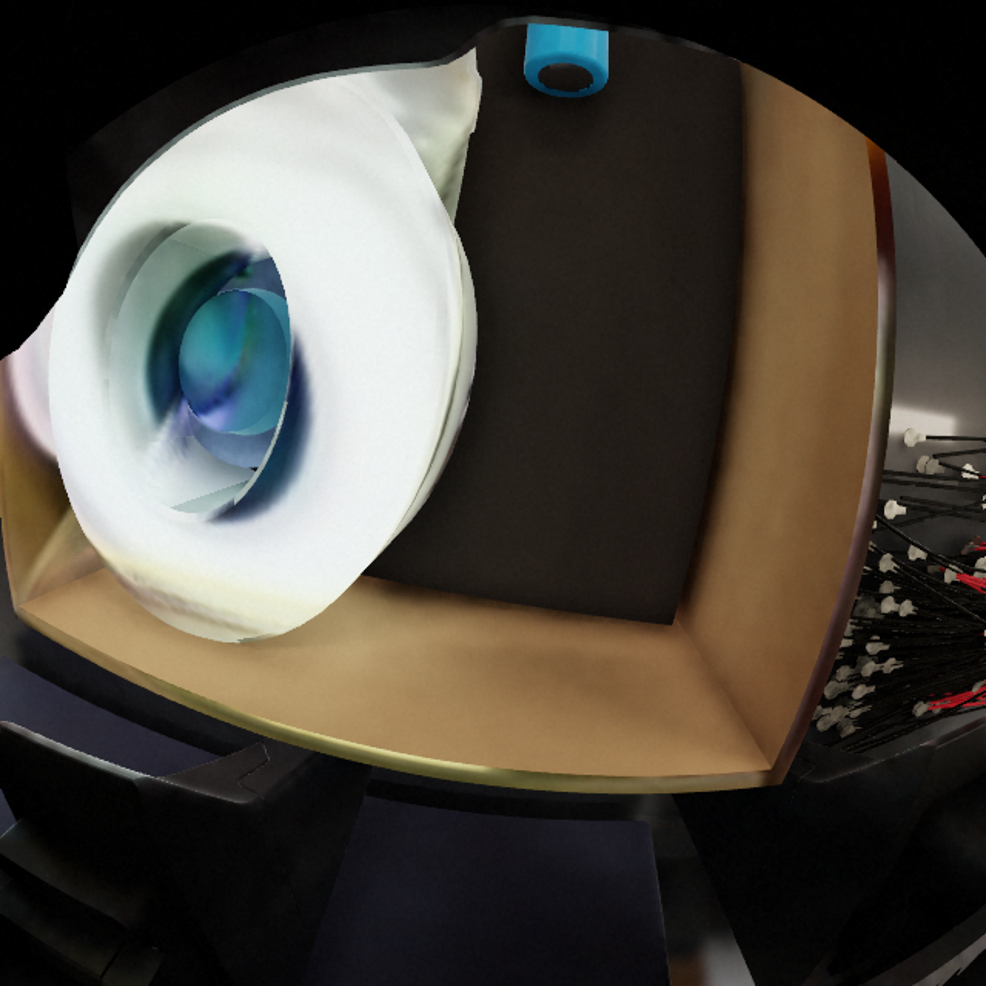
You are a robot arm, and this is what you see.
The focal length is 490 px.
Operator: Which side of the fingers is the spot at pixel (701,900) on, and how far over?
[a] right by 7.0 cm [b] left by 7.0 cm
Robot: a
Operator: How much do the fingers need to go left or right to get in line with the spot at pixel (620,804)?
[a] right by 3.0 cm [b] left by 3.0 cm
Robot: a
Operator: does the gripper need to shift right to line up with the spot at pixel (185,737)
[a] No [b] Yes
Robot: a
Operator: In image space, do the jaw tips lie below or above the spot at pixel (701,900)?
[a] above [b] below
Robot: a
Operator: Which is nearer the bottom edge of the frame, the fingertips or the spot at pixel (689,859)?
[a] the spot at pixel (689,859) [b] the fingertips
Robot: a
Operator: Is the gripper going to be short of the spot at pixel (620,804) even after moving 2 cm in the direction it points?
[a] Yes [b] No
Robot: b
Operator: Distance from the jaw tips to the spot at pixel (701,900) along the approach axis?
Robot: 1.1 cm.
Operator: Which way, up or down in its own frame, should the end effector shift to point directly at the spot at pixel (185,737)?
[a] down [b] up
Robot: a
